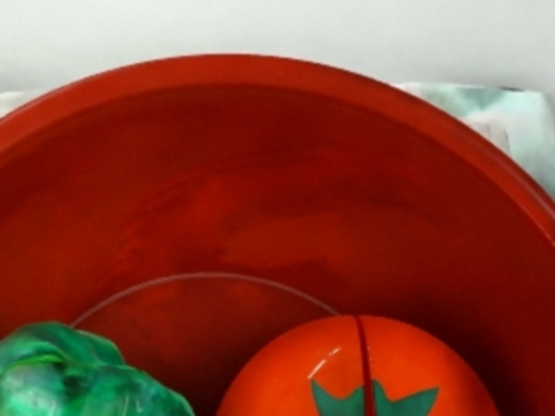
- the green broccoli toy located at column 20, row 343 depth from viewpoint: 79.0cm
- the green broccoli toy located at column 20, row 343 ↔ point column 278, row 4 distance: 10.8cm
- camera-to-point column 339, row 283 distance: 83.3cm
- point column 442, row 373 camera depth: 79.7cm
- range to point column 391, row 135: 79.3cm
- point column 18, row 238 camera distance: 81.2cm
